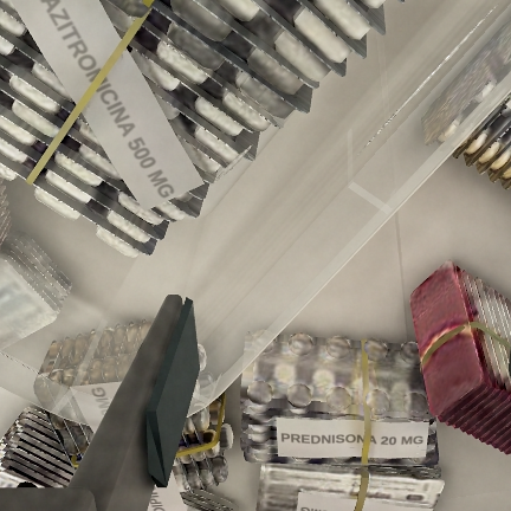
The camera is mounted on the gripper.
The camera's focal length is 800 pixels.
Prompt: Does point (398, 244) lie left or right of the jaws?
1: right 2: left
Response: 1

Prompt: left or right of the gripper, point (455, 214)?
1: right 2: left
Response: 1

Prompt: Moving forward 8 cm along where it's aimed, does the hand stay short of point (398, 244)?
1: Yes 2: No
Response: 1

Prompt: fingertips to point (455, 214), forward component along the gripper's pointing direction only?
1: 14.8 cm 2: 7.5 cm 3: 3.8 cm
Response: 1

